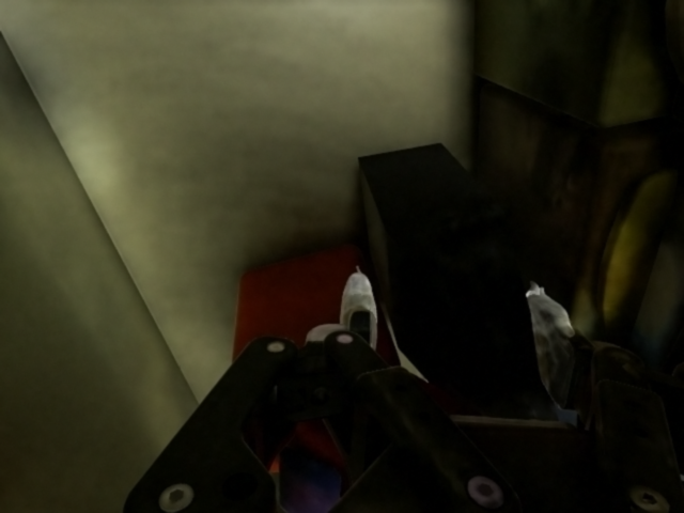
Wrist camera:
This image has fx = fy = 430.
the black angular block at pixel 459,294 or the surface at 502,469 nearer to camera It's the surface at 502,469.
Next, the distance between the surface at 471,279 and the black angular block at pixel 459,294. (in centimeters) 0.7 centimeters
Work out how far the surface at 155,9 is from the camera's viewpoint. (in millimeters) 175 millimeters or so.
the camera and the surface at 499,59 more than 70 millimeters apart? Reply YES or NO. YES.
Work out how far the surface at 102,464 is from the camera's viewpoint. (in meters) About 0.178 meters.
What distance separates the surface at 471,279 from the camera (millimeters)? The camera is 150 millimeters from the surface at 471,279.
